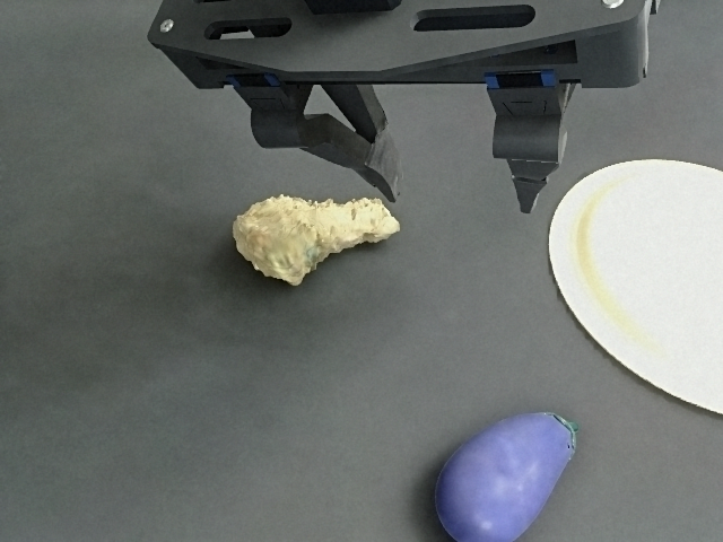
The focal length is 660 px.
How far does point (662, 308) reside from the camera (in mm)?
327

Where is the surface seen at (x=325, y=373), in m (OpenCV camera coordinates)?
(-0.017, 0.048, 0.307)

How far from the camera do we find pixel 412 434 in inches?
11.51

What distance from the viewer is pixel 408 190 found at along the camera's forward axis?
38.7cm

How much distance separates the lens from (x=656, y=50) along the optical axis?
1.650 ft

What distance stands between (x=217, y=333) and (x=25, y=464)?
96mm

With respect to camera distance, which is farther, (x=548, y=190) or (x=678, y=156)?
(x=678, y=156)

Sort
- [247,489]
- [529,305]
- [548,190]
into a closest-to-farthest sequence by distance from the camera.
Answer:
[247,489], [529,305], [548,190]

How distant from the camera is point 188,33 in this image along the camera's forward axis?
20.1 centimetres

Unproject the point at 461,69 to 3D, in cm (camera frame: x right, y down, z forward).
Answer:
(2.7, -5.4, 17.6)

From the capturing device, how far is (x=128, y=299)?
0.323 metres

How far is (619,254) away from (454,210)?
9.3 cm

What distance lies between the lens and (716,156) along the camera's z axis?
0.430 metres

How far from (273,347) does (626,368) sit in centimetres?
17.3

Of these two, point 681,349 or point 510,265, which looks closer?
point 681,349

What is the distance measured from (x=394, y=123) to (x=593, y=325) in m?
0.180

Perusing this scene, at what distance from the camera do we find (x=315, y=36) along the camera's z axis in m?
0.180
